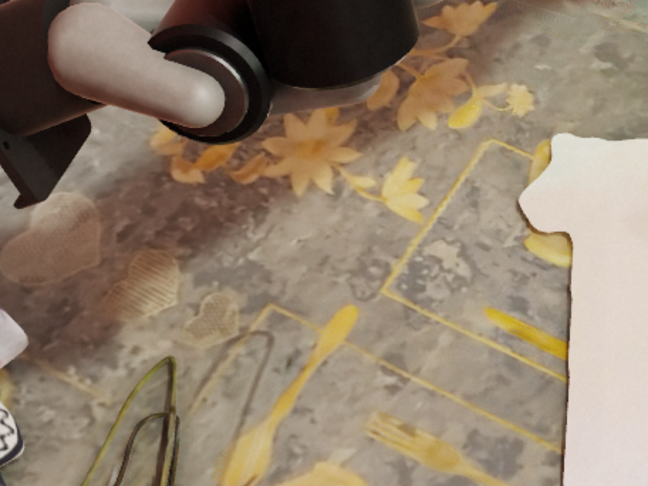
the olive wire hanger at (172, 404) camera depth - 42 in
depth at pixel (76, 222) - 45 in
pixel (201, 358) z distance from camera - 43 in
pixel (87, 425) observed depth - 42 in
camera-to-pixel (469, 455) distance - 41 in
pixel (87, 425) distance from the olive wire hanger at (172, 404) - 2 in
